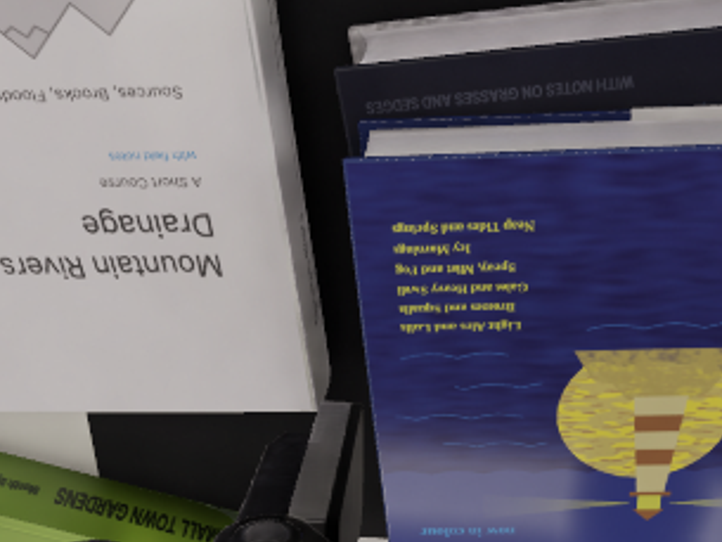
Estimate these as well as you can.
* **measured depth of the dark book near [472, 57] (metres):** 0.36
* **viewer distance to the spot at [188, 455] (metres):** 0.56
* **Distance (the blue book near [564, 318], the white book near [55, 266]) (metres):** 0.22
* **farther from viewpoint the blue book near [564, 318] vs the white book near [55, 266]:** white book
* **camera range to the spot at [557, 128] (metres):** 0.37
* **the spot at [50, 133] camera depth (metres):** 0.41
* **the spot at [294, 86] distance from viewpoint (metres):** 0.43
* **the spot at [266, 457] camera range (metres):** 0.14
